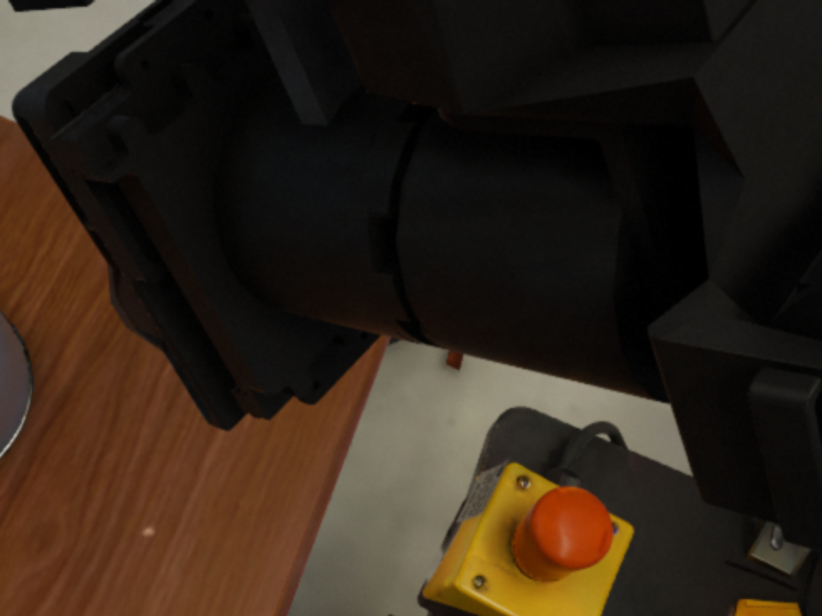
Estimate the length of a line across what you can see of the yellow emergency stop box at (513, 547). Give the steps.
Real size ≈ 8.2 cm
Opposite edges: (454, 517), (607, 595)
Size in pixels = √((607 - 454)² + (595 - 517)²) = 172 px
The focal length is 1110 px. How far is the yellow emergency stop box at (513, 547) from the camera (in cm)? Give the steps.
Distance = focal length · real size / size in pixels = 1110 · 8.2 / 172 = 52.9 cm
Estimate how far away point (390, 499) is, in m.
1.39
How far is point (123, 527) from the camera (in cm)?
54.8
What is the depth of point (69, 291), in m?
0.59
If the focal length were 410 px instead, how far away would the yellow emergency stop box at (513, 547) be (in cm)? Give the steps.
Distance = focal length · real size / size in pixels = 410 · 8.2 / 172 = 19.5 cm
